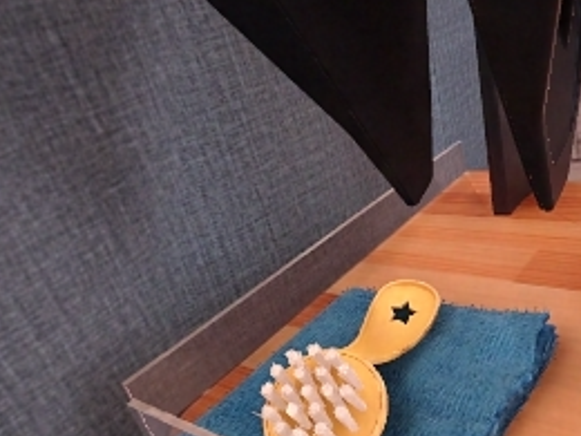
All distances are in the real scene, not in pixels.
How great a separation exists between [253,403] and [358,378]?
0.06m

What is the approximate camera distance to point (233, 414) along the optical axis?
218 mm

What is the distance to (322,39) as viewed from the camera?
0.469 feet

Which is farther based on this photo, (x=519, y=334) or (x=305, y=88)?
(x=519, y=334)

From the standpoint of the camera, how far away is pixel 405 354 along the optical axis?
0.714 ft

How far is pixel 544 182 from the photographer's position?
13.0 cm

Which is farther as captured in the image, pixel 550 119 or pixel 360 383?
pixel 360 383

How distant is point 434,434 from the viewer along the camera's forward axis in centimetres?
17.4

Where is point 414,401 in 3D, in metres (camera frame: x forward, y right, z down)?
(0.192, 0.042, 0.062)

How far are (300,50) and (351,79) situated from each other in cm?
1.5

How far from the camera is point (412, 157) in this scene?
0.538ft

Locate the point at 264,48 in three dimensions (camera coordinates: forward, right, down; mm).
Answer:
(150, -5, -40)

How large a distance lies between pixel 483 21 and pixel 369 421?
0.12 m

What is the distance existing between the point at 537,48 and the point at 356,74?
0.05 meters

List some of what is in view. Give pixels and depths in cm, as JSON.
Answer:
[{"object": "yellow brush", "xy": [316, 412], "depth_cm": 16.8}]

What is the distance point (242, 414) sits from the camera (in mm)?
216

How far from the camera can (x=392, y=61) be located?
158mm

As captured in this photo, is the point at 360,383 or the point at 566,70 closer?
the point at 566,70
